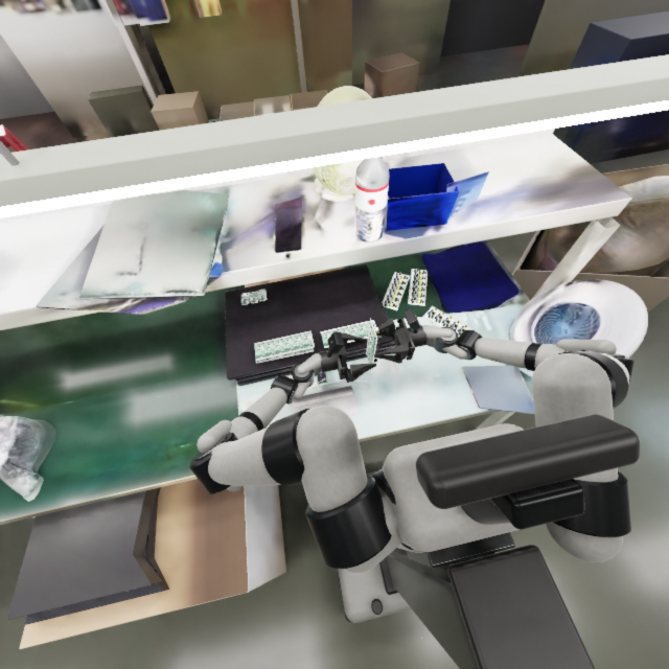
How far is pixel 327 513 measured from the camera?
1.155 feet

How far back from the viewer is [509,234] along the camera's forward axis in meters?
0.80

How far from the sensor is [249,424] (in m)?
0.64

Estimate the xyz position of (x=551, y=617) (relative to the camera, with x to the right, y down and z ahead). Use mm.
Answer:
(227, 297, 327)

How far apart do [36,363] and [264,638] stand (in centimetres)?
136.2

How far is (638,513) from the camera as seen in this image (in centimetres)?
139.9

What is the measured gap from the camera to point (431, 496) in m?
0.24

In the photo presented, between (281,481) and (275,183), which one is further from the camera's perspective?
(275,183)

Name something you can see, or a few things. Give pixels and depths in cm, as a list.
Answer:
- dark rectangular slab (294,240): 75.6 cm
- dark blue cloth (457,283): 120.0 cm
- black mat (272,317): 109.4 cm
- blue bin (416,201): 69.7 cm

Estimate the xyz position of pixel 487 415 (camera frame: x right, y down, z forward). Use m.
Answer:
(0.822, 0.435, 1.673)

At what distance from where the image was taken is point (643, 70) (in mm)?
432

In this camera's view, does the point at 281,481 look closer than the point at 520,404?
Yes

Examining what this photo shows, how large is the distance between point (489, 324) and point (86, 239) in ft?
4.08

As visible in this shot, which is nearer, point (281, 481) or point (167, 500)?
point (281, 481)

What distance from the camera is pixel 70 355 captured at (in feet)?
3.67

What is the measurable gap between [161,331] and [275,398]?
2.209ft

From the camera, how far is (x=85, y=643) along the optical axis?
1.26 metres

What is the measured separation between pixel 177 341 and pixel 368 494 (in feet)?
3.26
